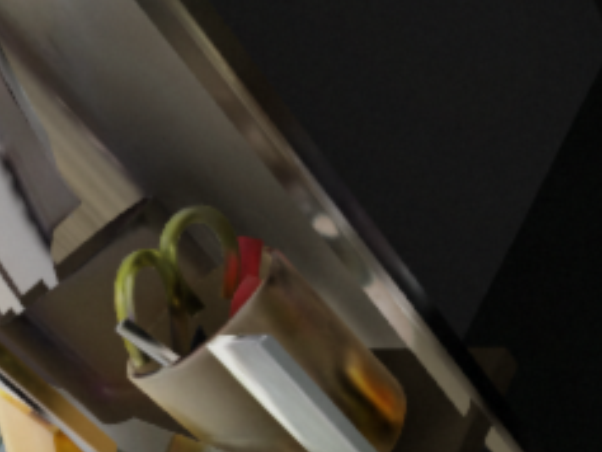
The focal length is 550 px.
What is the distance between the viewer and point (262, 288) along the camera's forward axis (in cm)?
20.8

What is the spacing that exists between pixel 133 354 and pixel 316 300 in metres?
0.080

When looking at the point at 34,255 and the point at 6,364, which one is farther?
the point at 34,255

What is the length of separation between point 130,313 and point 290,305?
6.9 cm

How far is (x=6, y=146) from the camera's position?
11.62 inches

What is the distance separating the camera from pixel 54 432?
19.3 centimetres

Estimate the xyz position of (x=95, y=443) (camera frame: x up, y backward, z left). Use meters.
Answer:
(-0.104, -0.244, 0.098)

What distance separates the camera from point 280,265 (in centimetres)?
22.2

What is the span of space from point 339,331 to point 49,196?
0.171 m

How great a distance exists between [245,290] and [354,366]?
0.184ft

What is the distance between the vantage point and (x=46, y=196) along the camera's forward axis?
28.7 cm

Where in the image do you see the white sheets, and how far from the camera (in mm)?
(1, 135), 296 mm

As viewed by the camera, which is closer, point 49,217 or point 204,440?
point 204,440

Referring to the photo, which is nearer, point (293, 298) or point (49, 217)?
point (293, 298)

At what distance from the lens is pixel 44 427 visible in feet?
0.667

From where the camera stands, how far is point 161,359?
0.205 meters

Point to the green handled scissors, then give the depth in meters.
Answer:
(179, 295), 0.221 meters

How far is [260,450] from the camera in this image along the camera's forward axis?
0.214 meters

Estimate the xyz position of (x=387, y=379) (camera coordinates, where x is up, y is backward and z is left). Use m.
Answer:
(-0.070, -0.245, -0.038)
